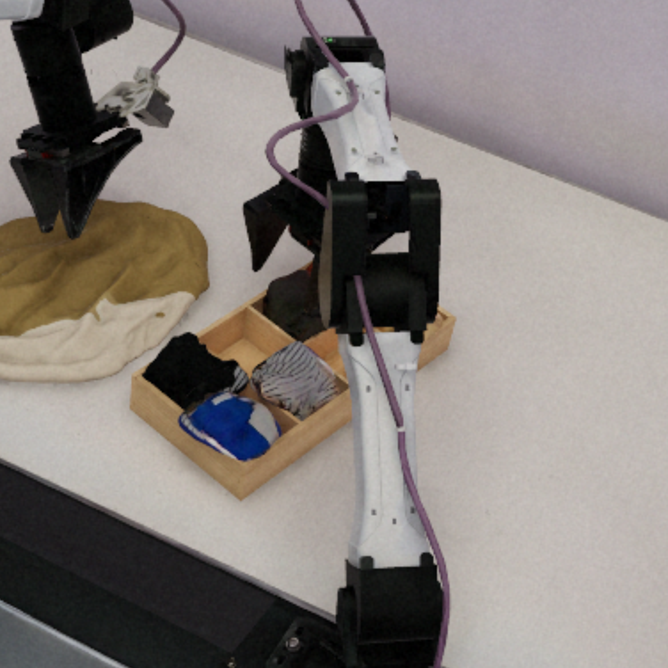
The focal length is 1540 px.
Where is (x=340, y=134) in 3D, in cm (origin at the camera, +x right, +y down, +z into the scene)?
(0.5, -16.9, 131.2)

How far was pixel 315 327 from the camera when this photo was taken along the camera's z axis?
1.59 metres

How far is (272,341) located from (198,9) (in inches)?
24.58

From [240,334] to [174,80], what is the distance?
0.46 metres

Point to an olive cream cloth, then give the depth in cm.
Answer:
(45, 308), 161.4 cm

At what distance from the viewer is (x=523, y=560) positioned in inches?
58.49

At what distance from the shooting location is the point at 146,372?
1.53 meters

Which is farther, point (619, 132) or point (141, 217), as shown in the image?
point (619, 132)

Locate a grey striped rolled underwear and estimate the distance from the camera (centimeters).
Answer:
(315, 382), 153.4 centimeters

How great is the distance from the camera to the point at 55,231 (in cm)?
169.2

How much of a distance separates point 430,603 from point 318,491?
280mm

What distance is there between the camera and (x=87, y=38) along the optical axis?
1512 mm

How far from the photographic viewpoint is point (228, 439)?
1471 millimetres

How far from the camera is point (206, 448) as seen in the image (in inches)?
58.86

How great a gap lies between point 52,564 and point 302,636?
24.4 cm

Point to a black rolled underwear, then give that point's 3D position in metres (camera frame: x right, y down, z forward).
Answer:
(185,384), at (-0.145, 0.050, 1.510)

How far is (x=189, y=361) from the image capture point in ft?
4.99

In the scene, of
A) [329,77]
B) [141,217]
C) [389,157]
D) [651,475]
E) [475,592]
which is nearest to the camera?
[389,157]

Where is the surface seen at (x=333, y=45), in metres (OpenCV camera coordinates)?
(-0.001, -0.261, 1.400)

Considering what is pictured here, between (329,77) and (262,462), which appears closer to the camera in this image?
(329,77)
